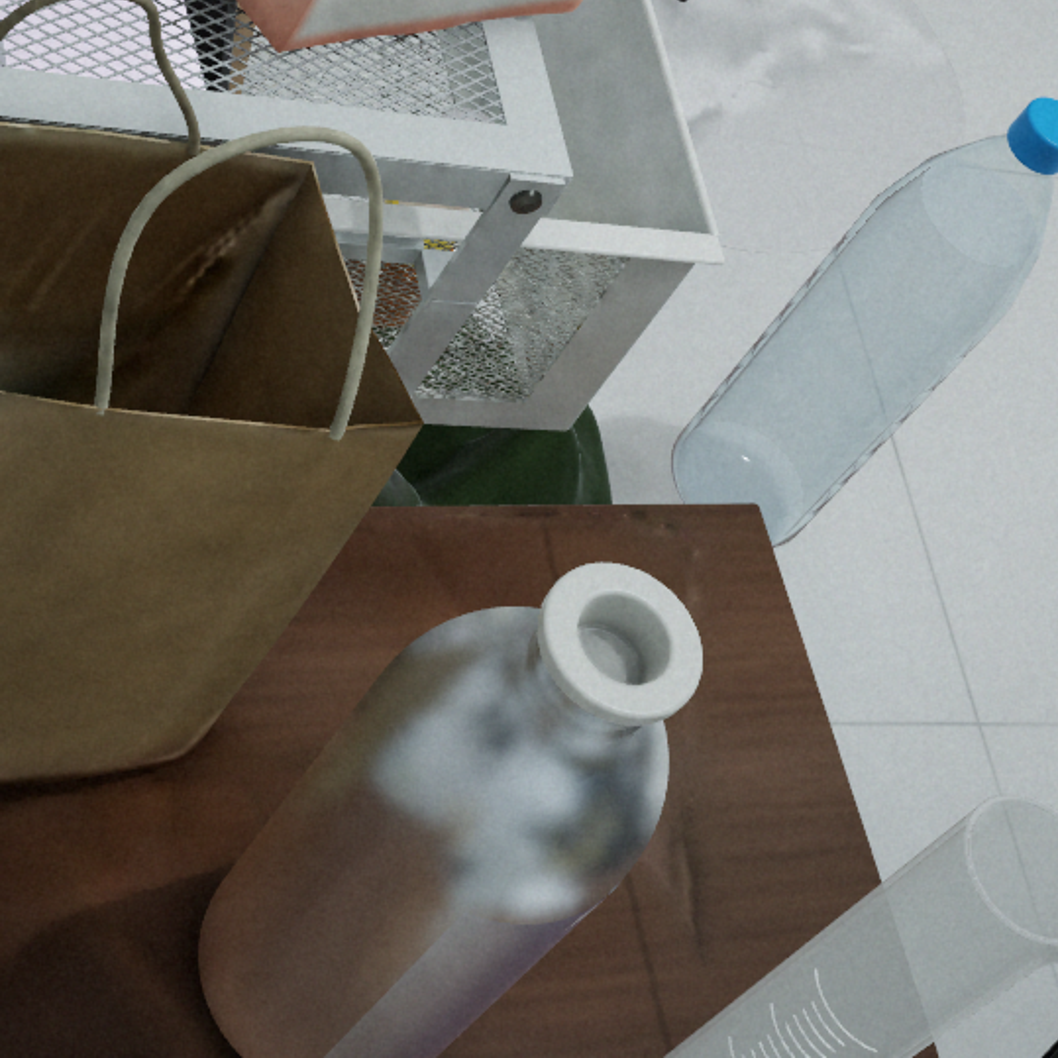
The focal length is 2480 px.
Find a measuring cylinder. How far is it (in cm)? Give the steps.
Pixel: (923, 939)
Opposite edges: (854, 904), (924, 1048)
Size in pixels = sqrt((924 - 854)^2 + (1048 - 904)^2) = 160 px
Actual size: about 3.2 cm
Distance = focal length * actual size / size in pixels = 2480 * 3.2 / 160 = 49.6 cm
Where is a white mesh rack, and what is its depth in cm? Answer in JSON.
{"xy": [554, 91], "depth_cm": 84.0}
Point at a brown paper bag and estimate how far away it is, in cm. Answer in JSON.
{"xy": [152, 434], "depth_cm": 54.3}
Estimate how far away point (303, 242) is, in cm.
60.7
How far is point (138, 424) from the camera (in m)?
0.54
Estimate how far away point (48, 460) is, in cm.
54.4
